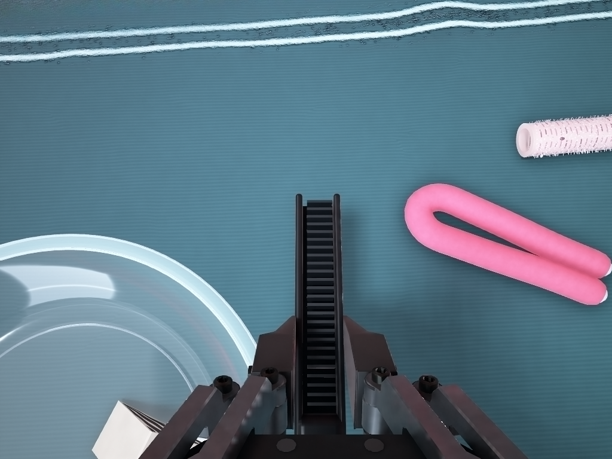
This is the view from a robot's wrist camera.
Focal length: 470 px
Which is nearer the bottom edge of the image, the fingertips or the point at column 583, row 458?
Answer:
the point at column 583, row 458
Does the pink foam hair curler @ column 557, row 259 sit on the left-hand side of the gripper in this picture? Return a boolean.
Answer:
false
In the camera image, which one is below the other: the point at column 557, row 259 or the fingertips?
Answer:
the fingertips
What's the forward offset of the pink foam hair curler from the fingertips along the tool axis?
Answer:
7.3 centimeters
